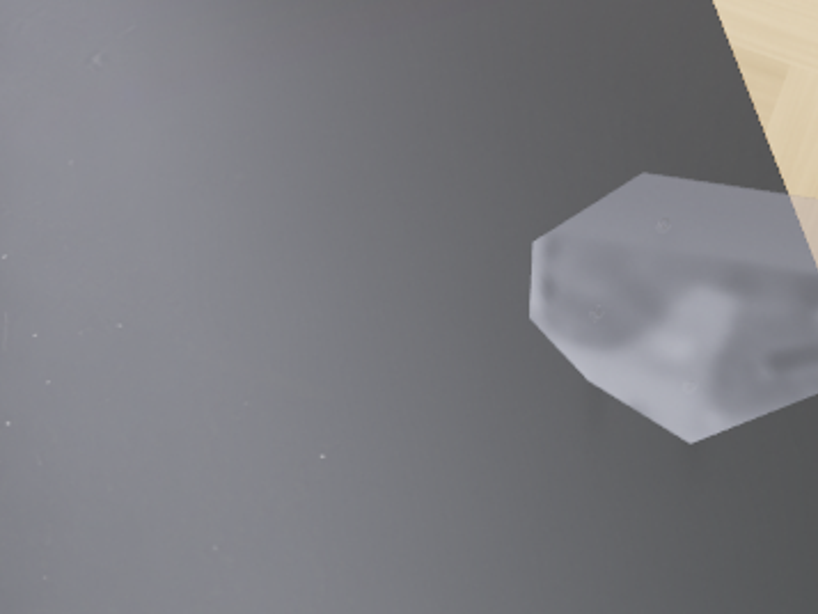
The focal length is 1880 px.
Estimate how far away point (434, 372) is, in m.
1.153
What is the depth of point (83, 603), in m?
1.115
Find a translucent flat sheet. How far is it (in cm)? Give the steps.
Position in the image: (706, 278)
Endpoints: (761, 416), (795, 194)
Apparent size = √((795 - 761)² + (416 - 194)²) = 225 px
True size ≈ 14.2 cm
Distance from the camera = focal length × true size / apparent size = 1880 × 14.2 / 225 = 118.6 cm
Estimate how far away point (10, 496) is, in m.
1.142
